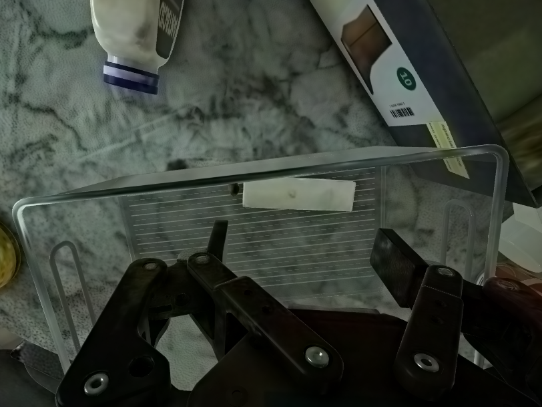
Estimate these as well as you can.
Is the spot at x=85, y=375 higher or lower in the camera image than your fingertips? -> Lower.
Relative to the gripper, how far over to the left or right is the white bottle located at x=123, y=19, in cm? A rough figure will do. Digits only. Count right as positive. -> -11
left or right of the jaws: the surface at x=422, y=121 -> right
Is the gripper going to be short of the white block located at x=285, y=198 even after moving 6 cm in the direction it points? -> Yes.
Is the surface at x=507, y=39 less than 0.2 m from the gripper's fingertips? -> No.
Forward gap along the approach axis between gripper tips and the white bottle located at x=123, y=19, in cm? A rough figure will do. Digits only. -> 7
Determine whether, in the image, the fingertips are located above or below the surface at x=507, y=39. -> Below.
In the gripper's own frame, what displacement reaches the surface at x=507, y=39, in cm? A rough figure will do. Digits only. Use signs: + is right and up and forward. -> (17, 11, 13)
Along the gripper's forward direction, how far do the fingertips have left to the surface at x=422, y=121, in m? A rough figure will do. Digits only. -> 0.06
